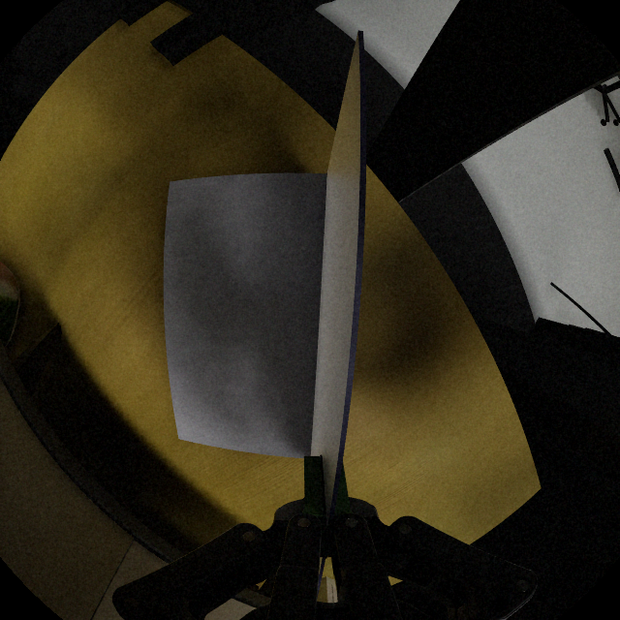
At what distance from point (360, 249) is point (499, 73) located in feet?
0.96

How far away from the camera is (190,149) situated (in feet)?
0.78

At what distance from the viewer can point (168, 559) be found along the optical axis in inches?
6.77

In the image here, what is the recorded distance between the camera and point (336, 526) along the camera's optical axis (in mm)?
73

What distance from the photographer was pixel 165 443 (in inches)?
11.41

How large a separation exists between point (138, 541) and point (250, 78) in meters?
0.51

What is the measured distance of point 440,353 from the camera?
277 mm

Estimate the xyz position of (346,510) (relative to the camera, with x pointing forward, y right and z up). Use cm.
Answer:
(8.3, 1.4, -7.5)

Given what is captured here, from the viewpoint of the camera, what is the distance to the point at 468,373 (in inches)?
11.12

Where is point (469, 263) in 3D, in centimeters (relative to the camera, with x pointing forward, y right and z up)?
(99.6, 66.5, 19.2)

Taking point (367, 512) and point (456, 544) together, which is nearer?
point (456, 544)

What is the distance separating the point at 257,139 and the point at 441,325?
0.903ft

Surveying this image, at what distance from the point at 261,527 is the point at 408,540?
37.3 cm

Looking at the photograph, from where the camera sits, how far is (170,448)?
0.29 m

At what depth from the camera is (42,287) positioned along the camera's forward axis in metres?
0.25

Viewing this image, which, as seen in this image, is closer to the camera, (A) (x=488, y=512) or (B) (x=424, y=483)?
(B) (x=424, y=483)

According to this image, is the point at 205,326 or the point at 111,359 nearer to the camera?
the point at 205,326
